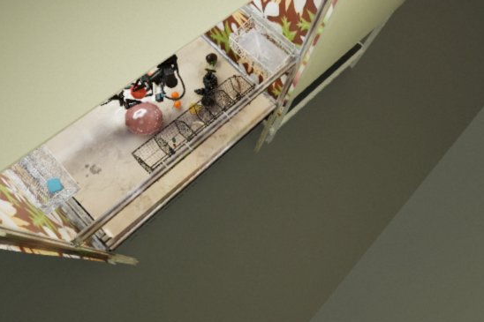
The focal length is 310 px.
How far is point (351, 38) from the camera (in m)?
1.805
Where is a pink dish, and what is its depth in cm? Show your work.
Location: (143, 119)
Edges: (128, 127), (160, 110)
Apparent span = sqrt((160 - 128)**2 + (127 - 110)**2) = 36 px
Actual span ~ 18.7 cm
Depth = focal length * actual span / apparent span = 310 * 18.7 / 36 = 161.0 cm
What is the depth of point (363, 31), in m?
1.922
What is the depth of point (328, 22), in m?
1.304
